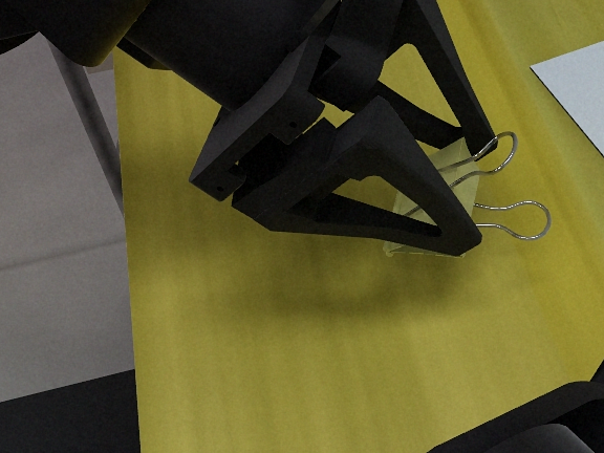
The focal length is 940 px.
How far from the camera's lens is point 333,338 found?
0.388 meters

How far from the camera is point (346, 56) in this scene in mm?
304

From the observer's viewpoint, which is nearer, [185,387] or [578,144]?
[185,387]

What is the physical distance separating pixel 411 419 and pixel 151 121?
218 millimetres

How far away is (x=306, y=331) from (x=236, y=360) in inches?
1.23

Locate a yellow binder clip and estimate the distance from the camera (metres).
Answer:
(454,174), 0.366 metres

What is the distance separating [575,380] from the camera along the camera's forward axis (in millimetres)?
361

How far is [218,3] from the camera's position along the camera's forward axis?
0.987ft

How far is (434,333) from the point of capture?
38.3 centimetres

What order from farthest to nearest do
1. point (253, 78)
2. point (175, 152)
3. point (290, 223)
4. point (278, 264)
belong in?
1. point (175, 152)
2. point (278, 264)
3. point (290, 223)
4. point (253, 78)

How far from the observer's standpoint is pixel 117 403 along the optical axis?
959mm

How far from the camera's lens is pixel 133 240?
43.7cm

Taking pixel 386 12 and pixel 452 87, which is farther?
pixel 452 87

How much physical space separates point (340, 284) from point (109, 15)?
162mm

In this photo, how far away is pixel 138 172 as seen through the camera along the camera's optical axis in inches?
18.31

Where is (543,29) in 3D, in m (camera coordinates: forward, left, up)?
(0.494, -0.129, 0.105)

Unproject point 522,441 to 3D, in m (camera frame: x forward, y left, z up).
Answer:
(0.131, -0.031, -0.030)

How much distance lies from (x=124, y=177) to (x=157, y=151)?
0.022 meters
